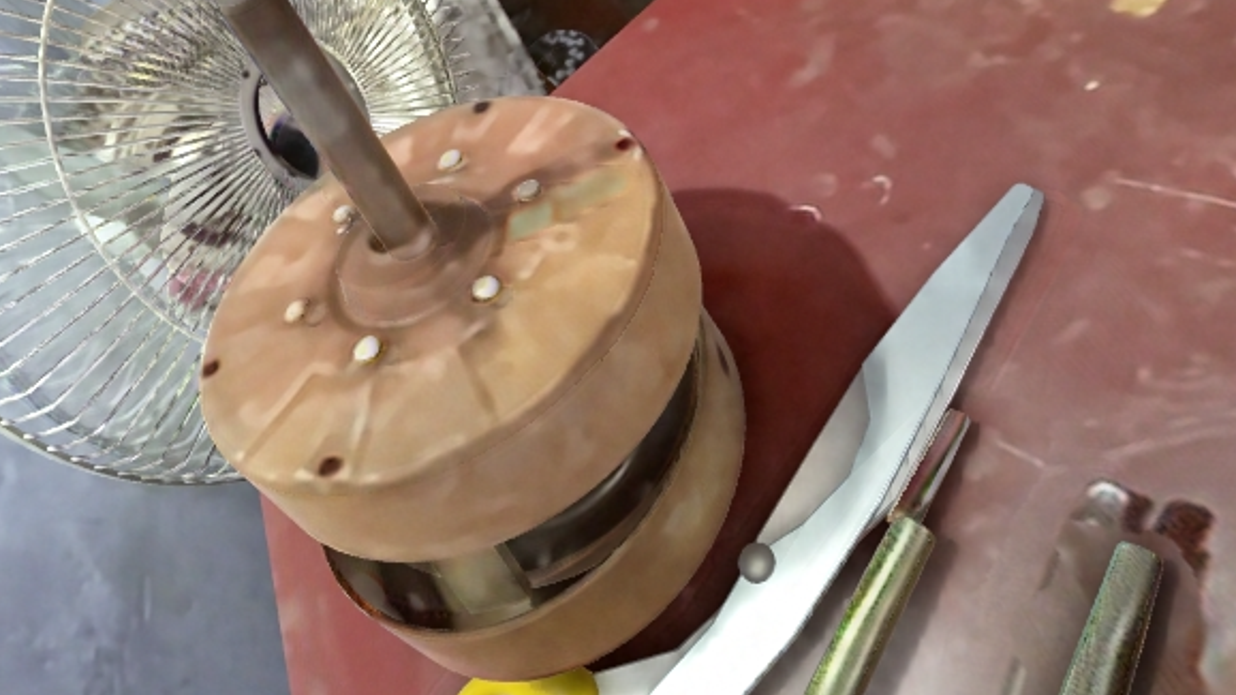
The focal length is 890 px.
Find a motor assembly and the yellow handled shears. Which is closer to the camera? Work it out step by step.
Motor assembly: at (411, 420), depth ≈ 19.6 cm
Yellow handled shears: at (901, 377), depth ≈ 24.6 cm
Depths: 19.6 < 24.6
Closer to the camera: motor assembly
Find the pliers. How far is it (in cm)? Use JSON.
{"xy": [850, 640], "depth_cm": 21.5}
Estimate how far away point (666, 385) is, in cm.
21.2
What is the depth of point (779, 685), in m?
0.23
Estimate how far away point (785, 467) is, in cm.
26.0
